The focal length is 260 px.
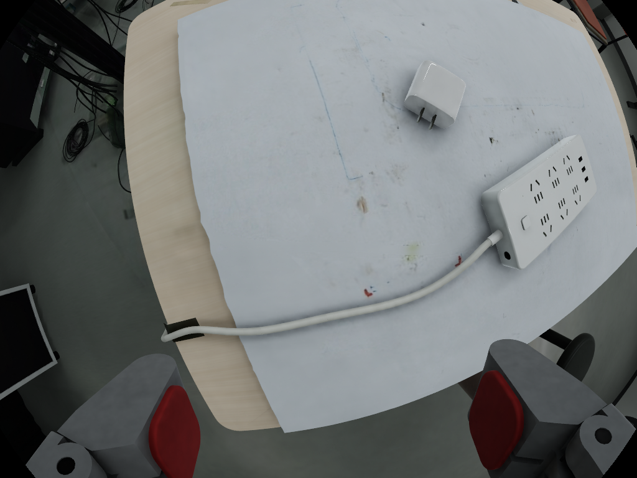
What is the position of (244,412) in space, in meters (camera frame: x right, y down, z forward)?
(-0.089, 0.207, 0.247)

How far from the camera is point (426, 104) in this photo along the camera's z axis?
188mm

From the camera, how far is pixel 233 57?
0.201m

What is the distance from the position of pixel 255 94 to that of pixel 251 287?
0.178 meters

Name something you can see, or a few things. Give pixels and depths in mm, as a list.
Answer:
- white power strip cord (396, 302): 216 mm
- white wall charger (438, 91): 182 mm

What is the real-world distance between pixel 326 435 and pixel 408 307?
1.251 m

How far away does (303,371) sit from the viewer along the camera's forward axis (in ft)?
0.746

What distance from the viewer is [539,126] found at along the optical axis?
0.216 meters

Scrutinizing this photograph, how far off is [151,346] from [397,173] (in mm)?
1305

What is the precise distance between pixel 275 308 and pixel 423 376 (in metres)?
0.177

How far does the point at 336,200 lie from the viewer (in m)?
0.216

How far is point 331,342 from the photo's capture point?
22.6 centimetres

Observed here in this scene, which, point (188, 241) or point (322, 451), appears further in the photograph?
point (322, 451)

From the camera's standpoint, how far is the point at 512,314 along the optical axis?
232mm

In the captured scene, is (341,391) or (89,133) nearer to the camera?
(341,391)

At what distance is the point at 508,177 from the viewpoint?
0.212 m

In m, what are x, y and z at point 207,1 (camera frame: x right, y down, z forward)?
(-0.144, -0.308, 0.206)

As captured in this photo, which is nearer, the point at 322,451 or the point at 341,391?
the point at 341,391
